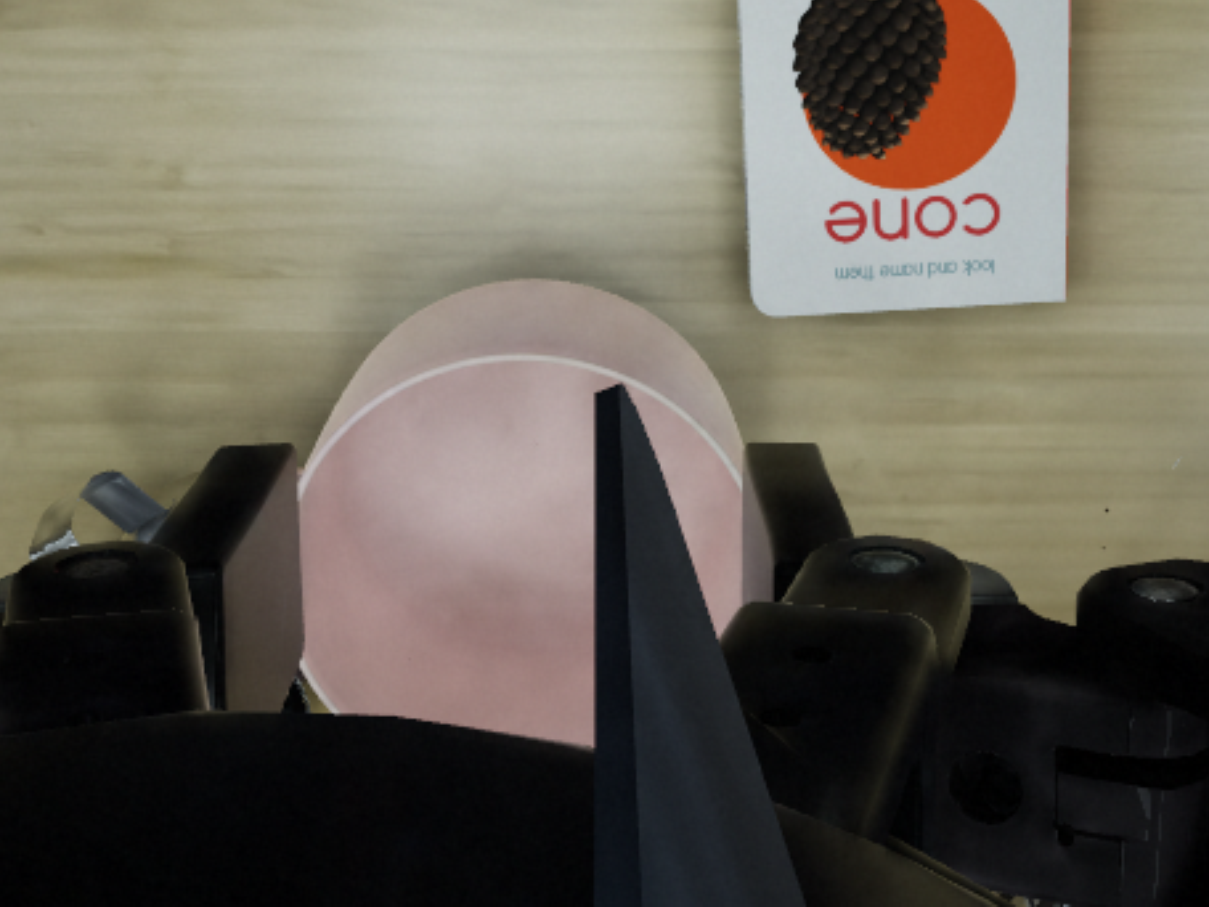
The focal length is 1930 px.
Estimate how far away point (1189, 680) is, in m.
0.12
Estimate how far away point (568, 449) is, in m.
0.57
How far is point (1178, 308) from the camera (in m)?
0.56
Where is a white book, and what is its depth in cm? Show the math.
Position in the image: (860, 197)
Endpoints: (742, 135), (1067, 122)
Span in pixels = √((1067 − 742)² + (135 − 122)²) = 325 px
True span ≈ 8.9 cm
Distance from the camera = focal length × true span ÷ span in pixels = 1930 × 8.9 ÷ 325 = 52.9 cm
